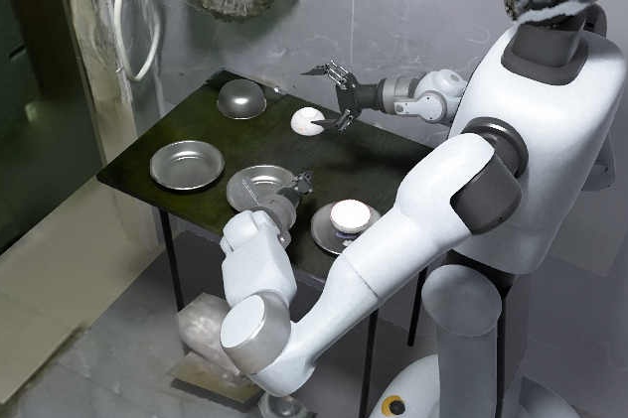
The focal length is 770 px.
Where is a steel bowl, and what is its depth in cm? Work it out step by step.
Position in the image: (235, 91)
Endpoints: (217, 99), (266, 99)
Size in pixels = 266 − 217 = 49 px
Actual size ≈ 11.9 cm
Depth = focal length × actual size ÷ size in pixels = 770 × 11.9 ÷ 49 = 187.0 cm
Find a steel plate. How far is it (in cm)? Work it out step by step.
Position in the image: (181, 167)
Endpoints: (149, 165), (223, 165)
Size in pixels = 223 − 149 = 74 px
Actual size ≈ 16.6 cm
Depth = focal length × actual size ÷ size in pixels = 770 × 16.6 ÷ 74 = 172.7 cm
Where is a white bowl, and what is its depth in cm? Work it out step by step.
Position in the image: (346, 215)
Endpoints: (331, 216), (370, 216)
Size in pixels = 370 − 331 = 39 px
Actual size ≈ 8.5 cm
Depth = focal length × actual size ÷ size in pixels = 770 × 8.5 ÷ 39 = 167.8 cm
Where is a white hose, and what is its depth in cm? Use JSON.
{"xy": [118, 37], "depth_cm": 188.3}
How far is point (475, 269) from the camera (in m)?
1.375
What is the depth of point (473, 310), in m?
1.330
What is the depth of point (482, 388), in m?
1.520
